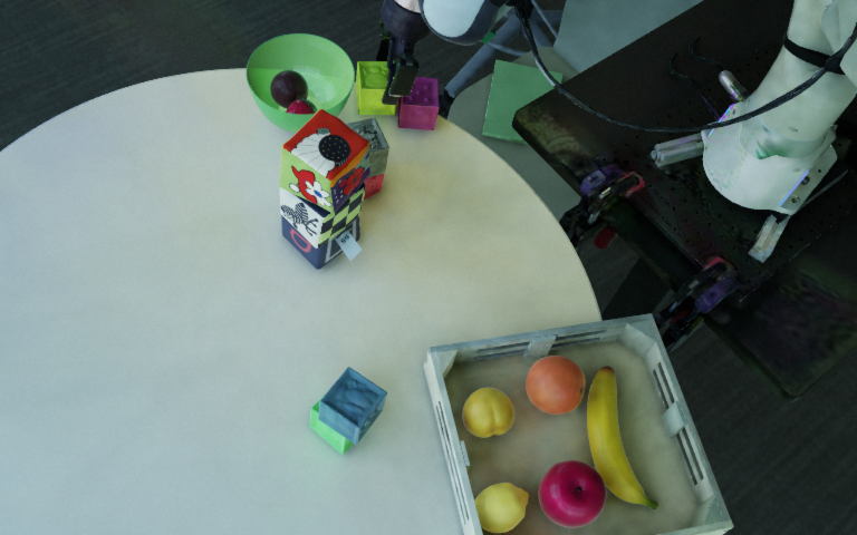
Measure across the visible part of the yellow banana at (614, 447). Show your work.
Physical size ≈ 15.7 cm
Endpoints: (592, 381), (633, 503)
Apparent size = √((633 − 592)² + (503 − 381)²) = 129 px
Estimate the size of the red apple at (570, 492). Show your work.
Physical size ≈ 7.5 cm
Endpoints: (547, 469), (596, 518)
Apparent size = √((596 − 547)² + (518 − 469)²) = 69 px
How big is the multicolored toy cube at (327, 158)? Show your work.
Physical size ≈ 10.4 cm
Endpoints: (298, 196), (350, 128)
Apparent size = √((350 − 298)² + (196 − 128)²) = 86 px
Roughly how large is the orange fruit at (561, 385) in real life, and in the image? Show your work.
Physical size ≈ 7.3 cm
Endpoints: (525, 385), (585, 385)
Apparent size = 585 − 525 = 60 px
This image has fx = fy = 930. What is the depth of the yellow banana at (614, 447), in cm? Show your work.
Distance = focal length × physical size ÷ apparent size = 930 × 15.7 ÷ 129 = 113.2 cm
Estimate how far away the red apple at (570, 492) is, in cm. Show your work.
Distance = focal length × physical size ÷ apparent size = 930 × 7.5 ÷ 69 = 101.1 cm
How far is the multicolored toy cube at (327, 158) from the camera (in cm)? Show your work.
Distance = focal length × physical size ÷ apparent size = 930 × 10.4 ÷ 86 = 112.5 cm
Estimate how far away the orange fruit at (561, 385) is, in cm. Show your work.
Distance = focal length × physical size ÷ apparent size = 930 × 7.3 ÷ 60 = 113.2 cm
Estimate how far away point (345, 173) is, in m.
1.050
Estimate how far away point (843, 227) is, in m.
1.447
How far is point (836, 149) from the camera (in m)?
1.509
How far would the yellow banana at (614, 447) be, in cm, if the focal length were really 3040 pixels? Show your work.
Distance = focal length × physical size ÷ apparent size = 3040 × 15.7 ÷ 129 = 370.0 cm
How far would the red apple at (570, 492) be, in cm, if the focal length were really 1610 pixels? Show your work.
Distance = focal length × physical size ÷ apparent size = 1610 × 7.5 ÷ 69 = 175.0 cm
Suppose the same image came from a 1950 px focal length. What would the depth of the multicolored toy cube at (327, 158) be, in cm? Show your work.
Distance = focal length × physical size ÷ apparent size = 1950 × 10.4 ÷ 86 = 235.8 cm
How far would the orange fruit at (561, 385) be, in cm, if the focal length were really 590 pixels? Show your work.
Distance = focal length × physical size ÷ apparent size = 590 × 7.3 ÷ 60 = 71.8 cm
